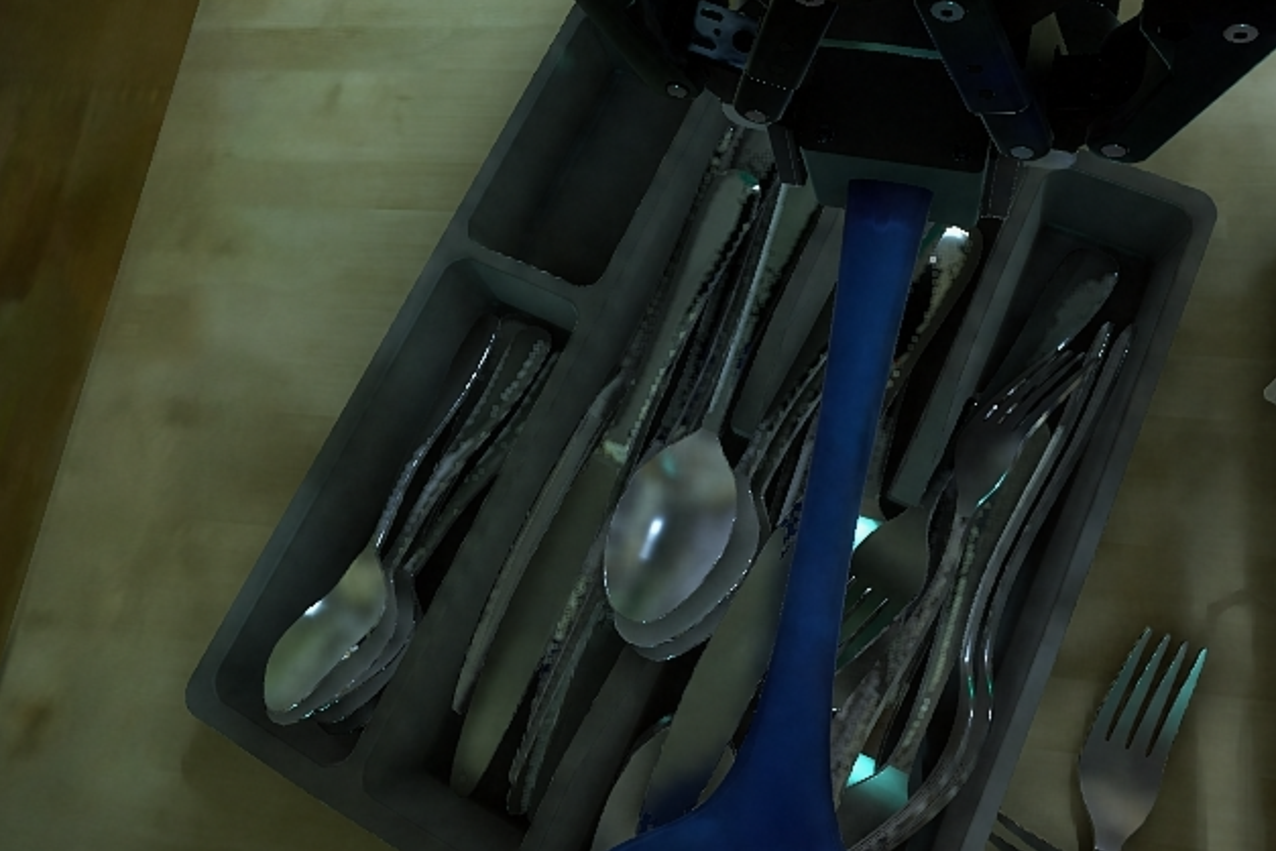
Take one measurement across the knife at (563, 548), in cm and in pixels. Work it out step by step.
Physical span ≈ 25.0 cm
Edge pixels: (449, 787), (746, 171)
Span in the image = √((746 - 449)² + (787 - 171)²) = 684 px
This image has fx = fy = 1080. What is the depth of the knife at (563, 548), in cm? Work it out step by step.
Distance = focal length · physical span / span in the image = 1080 · 25.0 / 684 = 39.5 cm
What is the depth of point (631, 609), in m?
0.36
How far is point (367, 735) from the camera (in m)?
0.36
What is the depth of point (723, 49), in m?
0.25
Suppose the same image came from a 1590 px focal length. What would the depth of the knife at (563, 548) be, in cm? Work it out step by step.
Distance = focal length · physical span / span in the image = 1590 · 25.0 / 684 = 58.1 cm
